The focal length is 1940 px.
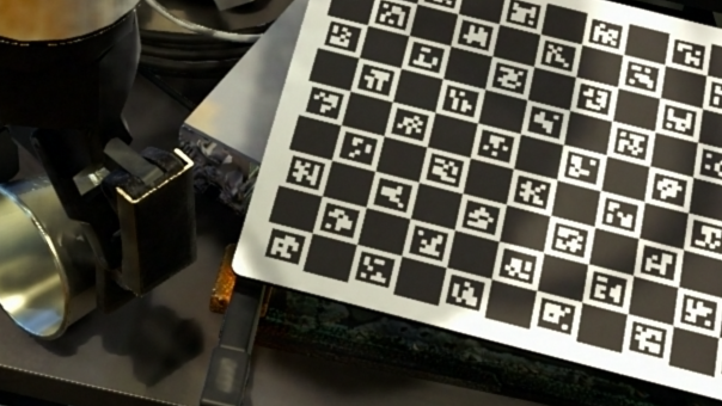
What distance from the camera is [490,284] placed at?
85.2 centimetres

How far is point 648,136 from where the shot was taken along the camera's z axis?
0.907 metres

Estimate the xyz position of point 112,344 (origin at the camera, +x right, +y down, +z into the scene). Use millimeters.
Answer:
(-111, 64, 868)

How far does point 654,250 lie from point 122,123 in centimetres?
25.4

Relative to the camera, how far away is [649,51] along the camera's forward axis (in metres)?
0.934

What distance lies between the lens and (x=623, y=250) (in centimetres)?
87.1

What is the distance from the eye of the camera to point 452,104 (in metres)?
0.901

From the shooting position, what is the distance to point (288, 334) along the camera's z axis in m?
0.879

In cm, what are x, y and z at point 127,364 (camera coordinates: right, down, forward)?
(-10.4, 7.2, 86.2)

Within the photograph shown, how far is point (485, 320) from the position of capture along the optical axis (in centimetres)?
84.2

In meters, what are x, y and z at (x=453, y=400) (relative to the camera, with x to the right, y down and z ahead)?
(0.041, 0.088, 0.874)

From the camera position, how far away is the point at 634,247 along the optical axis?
87.2 centimetres

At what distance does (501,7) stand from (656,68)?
7.9 centimetres

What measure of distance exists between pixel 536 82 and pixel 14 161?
245mm

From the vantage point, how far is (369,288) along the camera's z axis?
0.842 meters
